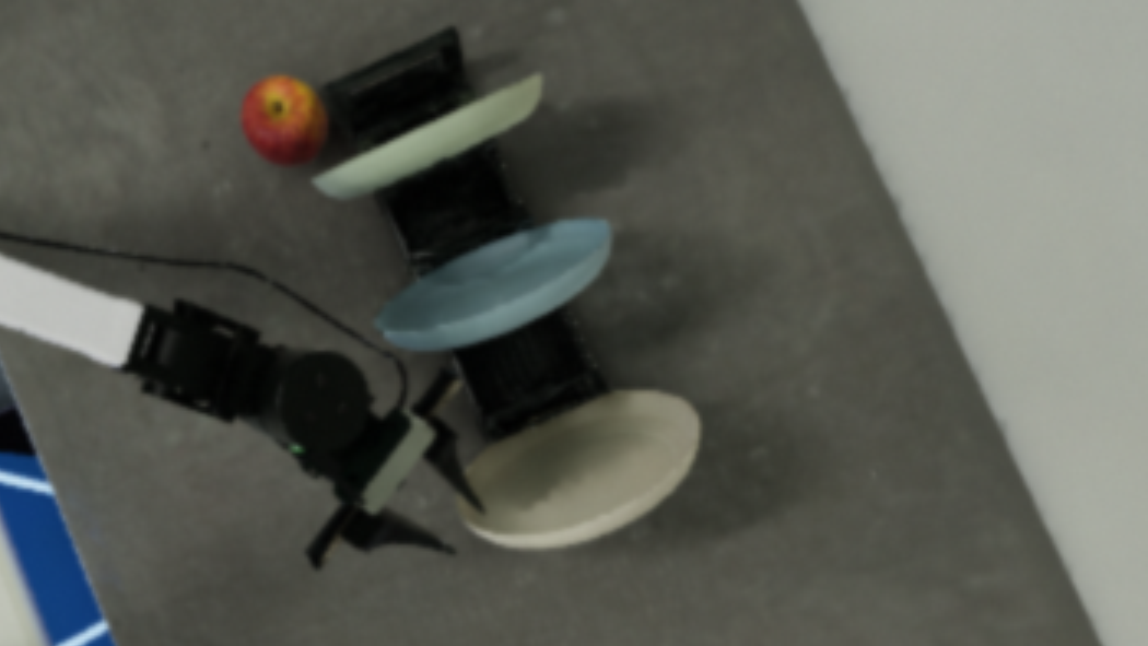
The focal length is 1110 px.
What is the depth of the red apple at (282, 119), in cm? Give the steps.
Actual size ~ 7.6 cm
Edges: (251, 88), (317, 155)
Size in the image = sqrt((317 - 251)**2 + (155 - 88)**2) = 94 px
Distance from the camera = focal length * actual size / size in the image = 1110 * 7.6 / 94 = 89.7 cm
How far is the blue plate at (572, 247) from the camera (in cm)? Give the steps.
Actual size ~ 18.0 cm
Edges: (381, 334), (609, 243)
Size in the image = sqrt((609 - 381)**2 + (334 - 243)**2) = 245 px
Distance from the camera = focal length * actual size / size in the image = 1110 * 18.0 / 245 = 81.6 cm
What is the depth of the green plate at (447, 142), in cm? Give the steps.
Actual size ~ 17.6 cm
Edges: (325, 193), (540, 93)
Size in the image = sqrt((540 - 325)**2 + (193 - 93)**2) = 237 px
Distance from the camera = focal length * actual size / size in the image = 1110 * 17.6 / 237 = 82.4 cm
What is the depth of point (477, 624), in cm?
94.8
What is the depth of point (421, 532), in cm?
80.7
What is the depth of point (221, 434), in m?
0.971
